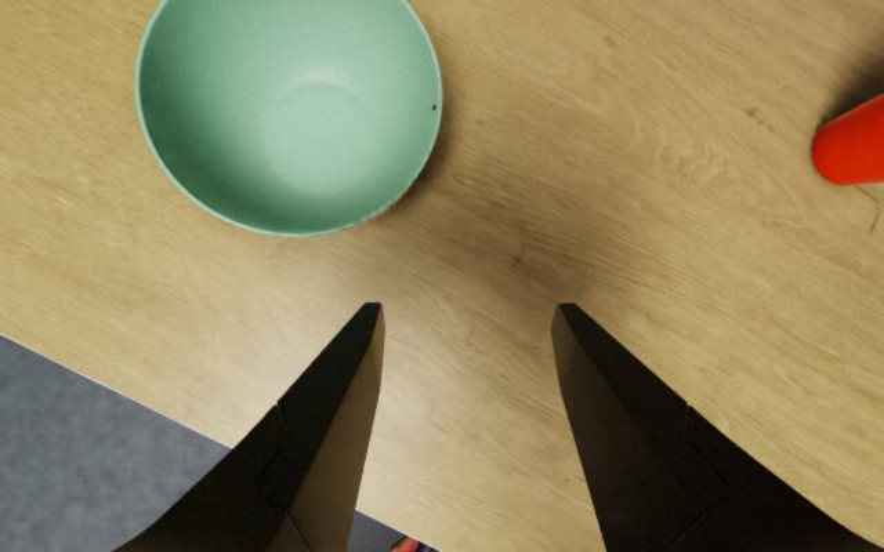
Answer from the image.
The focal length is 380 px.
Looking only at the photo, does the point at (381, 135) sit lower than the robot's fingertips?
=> no
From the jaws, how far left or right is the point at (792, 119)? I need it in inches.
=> right by 10.4
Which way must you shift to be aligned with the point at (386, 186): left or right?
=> left
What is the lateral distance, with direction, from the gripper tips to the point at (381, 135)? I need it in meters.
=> left by 0.047
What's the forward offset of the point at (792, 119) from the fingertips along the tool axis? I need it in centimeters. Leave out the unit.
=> 23.8
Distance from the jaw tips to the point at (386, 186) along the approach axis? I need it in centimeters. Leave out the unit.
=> 15.6
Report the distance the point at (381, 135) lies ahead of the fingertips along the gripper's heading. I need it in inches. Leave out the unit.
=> 7.5
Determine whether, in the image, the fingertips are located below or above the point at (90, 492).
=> above
